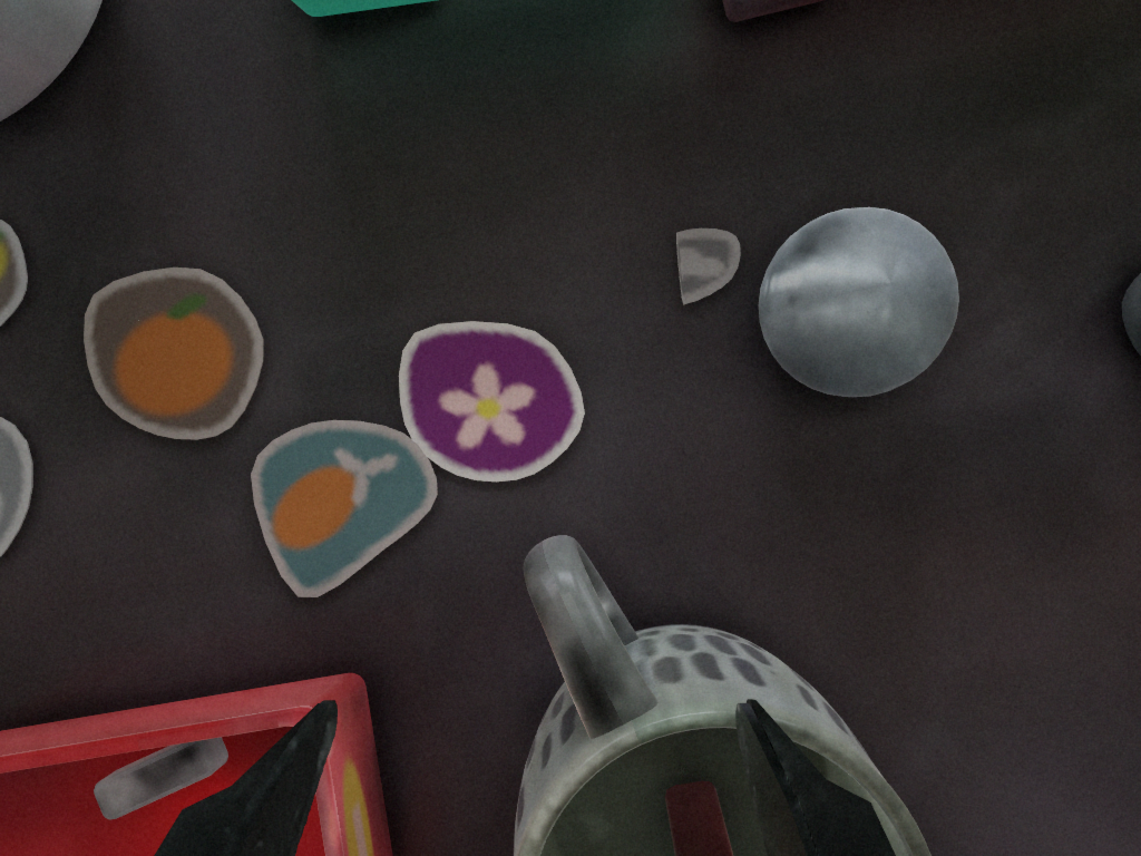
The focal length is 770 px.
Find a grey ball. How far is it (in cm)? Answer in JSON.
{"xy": [820, 299], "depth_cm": 21.0}
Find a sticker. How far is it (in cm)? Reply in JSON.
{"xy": [321, 542], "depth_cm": 26.2}
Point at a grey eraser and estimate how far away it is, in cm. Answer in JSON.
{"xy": [187, 768], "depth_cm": 24.7}
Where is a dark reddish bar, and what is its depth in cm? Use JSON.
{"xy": [706, 837], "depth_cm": 22.3}
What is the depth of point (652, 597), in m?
0.259
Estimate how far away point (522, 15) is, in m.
0.268
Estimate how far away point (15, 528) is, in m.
0.265
